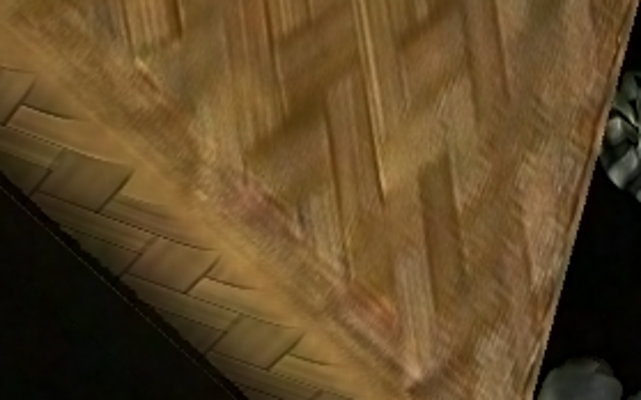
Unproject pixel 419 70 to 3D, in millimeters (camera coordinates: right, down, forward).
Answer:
(26, -34, 1104)

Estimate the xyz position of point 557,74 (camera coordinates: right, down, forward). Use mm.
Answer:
(66, -35, 1176)

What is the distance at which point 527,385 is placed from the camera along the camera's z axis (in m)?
1.172

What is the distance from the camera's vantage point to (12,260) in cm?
99.7

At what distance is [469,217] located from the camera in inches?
44.71

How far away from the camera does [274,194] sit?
1047mm

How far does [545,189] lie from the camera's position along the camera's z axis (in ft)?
3.852

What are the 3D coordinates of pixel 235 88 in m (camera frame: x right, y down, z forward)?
(-0.021, -0.027, 1.027)

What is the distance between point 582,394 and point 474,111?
45.8cm

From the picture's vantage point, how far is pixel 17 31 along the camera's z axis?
0.956 m

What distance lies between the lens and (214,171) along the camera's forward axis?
102.4cm

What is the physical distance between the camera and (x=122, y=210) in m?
1.031

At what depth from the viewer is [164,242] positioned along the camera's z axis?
104.5 cm
